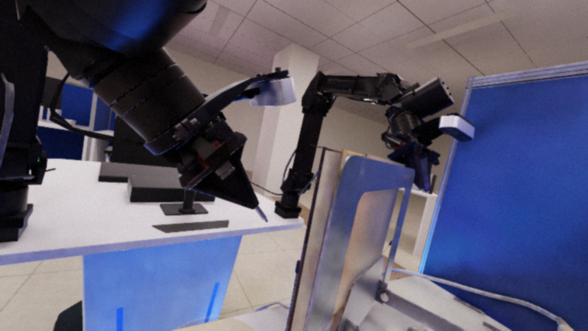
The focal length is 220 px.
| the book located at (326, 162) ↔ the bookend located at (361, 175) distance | 4 centimetres. |
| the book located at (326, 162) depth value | 21 centimetres. |
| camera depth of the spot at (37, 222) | 40 centimetres. |
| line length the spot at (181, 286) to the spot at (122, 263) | 17 centimetres. |
